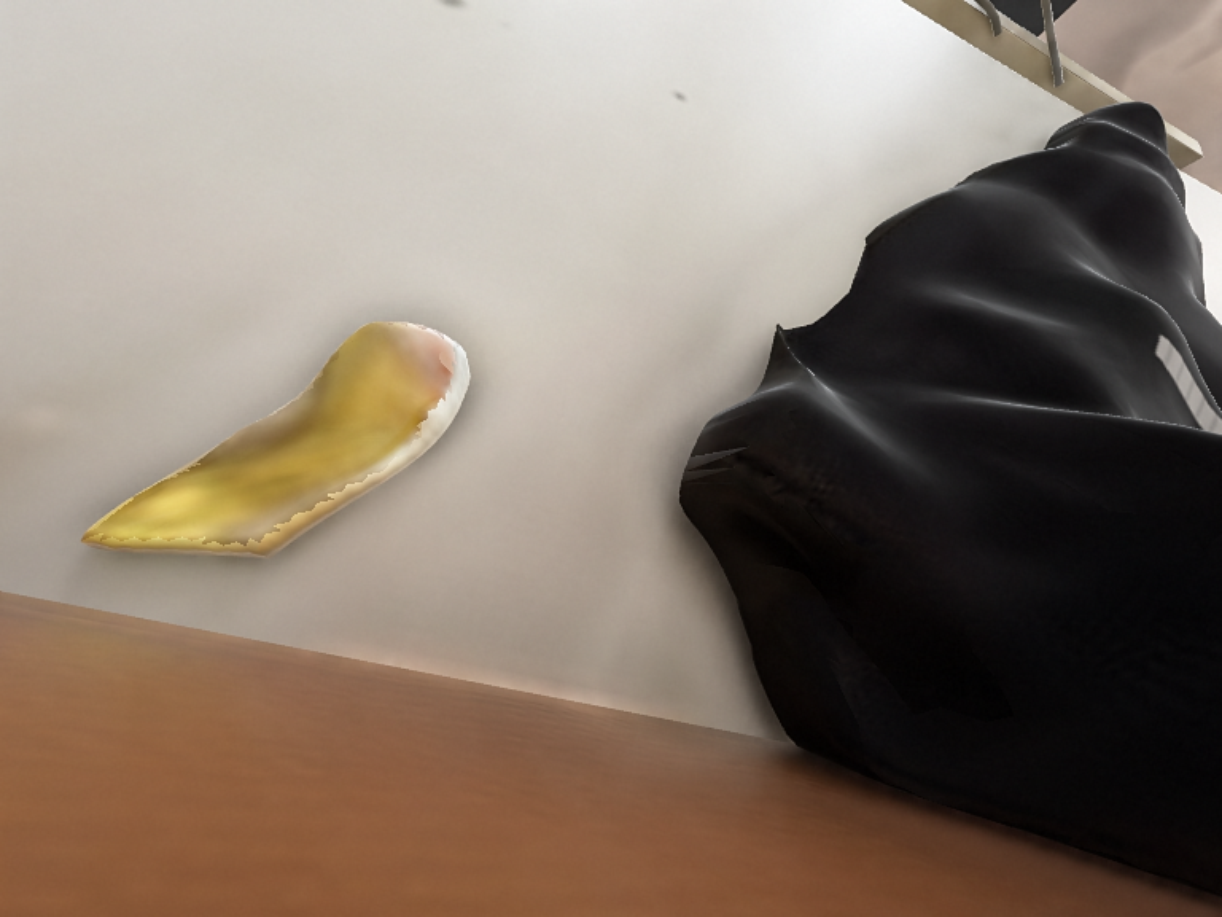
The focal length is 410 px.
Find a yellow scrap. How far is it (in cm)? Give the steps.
Position in the image: (411, 374)
Opposite edges: (254, 421), (325, 518)
Apparent size = √((325 − 254)² + (518 − 421)²) = 120 px
Physical size ≈ 1.8 cm
Distance = focal length × physical size / apparent size = 410 × 1.8 / 120 = 6.2 cm
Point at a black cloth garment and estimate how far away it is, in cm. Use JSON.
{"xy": [1030, 317], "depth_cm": 9.7}
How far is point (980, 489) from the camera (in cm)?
6.2
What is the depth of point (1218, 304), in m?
0.176
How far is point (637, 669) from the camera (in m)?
0.072
